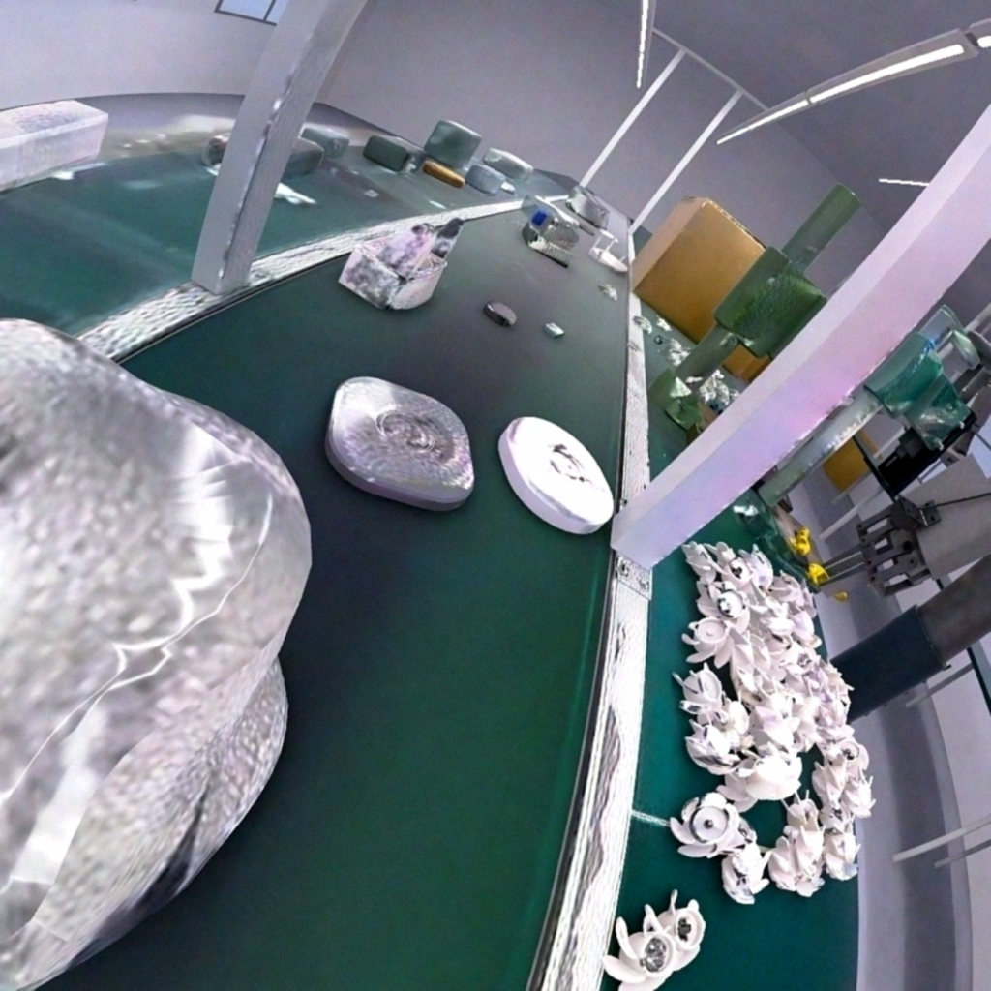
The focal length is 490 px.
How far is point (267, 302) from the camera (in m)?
0.379
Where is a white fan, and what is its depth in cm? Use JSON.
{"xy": [846, 854], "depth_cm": 23.0}
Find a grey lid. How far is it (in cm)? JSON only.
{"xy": [381, 427], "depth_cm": 33.1}
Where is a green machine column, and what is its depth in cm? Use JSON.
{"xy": [766, 290], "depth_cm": 55.4}
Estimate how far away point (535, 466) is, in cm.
39.3
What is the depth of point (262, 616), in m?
0.127
